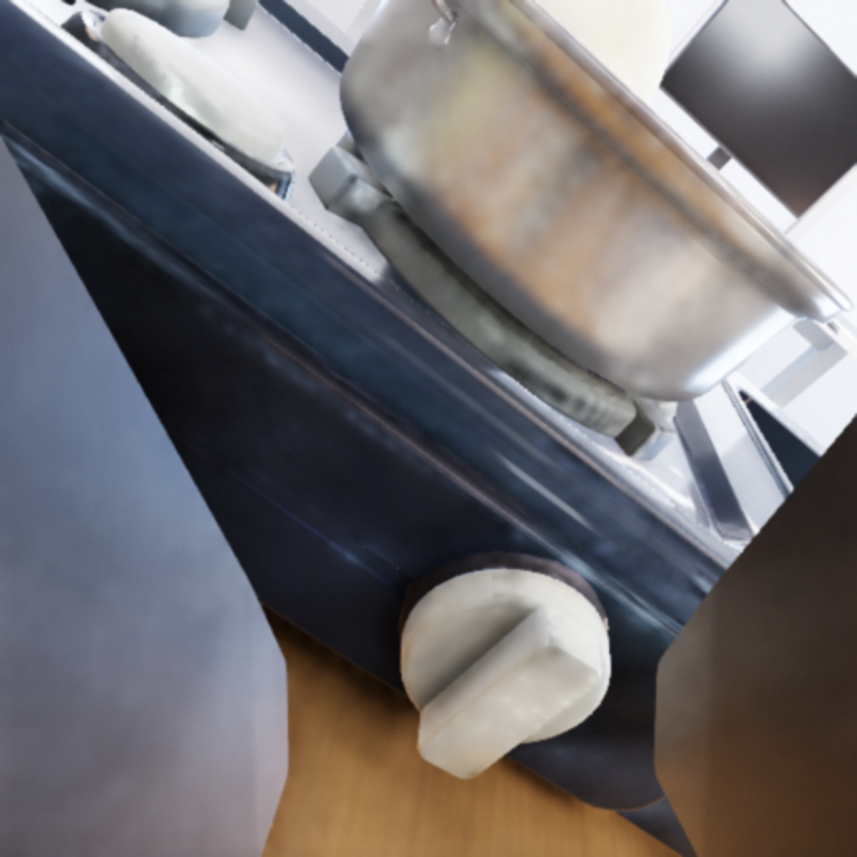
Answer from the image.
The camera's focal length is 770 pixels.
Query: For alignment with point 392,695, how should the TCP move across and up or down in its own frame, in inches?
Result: left 0.4, down 0.6
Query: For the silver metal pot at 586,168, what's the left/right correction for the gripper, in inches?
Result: right 0.6
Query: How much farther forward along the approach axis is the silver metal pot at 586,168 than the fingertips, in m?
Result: 0.027
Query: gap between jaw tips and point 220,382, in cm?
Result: 4.6
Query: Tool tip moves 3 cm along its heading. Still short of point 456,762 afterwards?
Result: no
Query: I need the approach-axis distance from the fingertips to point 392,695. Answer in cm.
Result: 3.6
